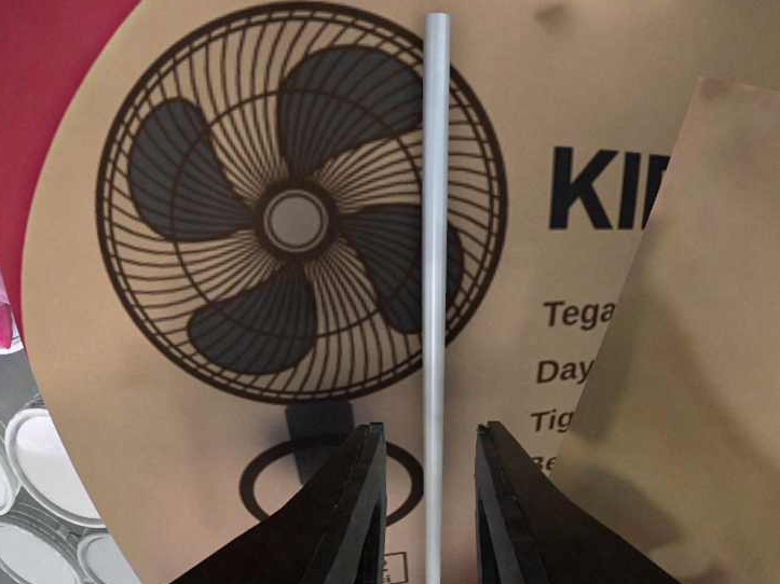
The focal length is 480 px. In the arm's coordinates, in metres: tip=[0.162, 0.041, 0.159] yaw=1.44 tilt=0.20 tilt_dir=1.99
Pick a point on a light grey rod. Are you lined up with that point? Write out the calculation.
Light grey rod: pixel (434, 119)
Spot straight below the gripper: (399, 321)
Gap right in the picture ~ 0.010 m
Gap up in the picture ~ 0.064 m
Picture right, in the arm's axes = (cos(yaw), sin(yaw)) = (cos(1.44), sin(1.44)) = (0.130, 0.991)
Picture up, in the arm's axes = (-sin(yaw), cos(yaw)) = (-0.991, 0.130)
Move = gap right * picture right + gap up * picture up = 0.010 * (0.130, 0.991) + 0.064 * (-0.991, 0.130) = (-0.062, 0.018) m
Target = tip + move = (0.162, 0.041) + (-0.062, 0.018) = (0.100, 0.059) m
Distance to move = sqrt((-0.062)**2 + 0.018**2) = 0.065 m
Lined up (within 0.02 m)? 0.065 >= 0.02, so no
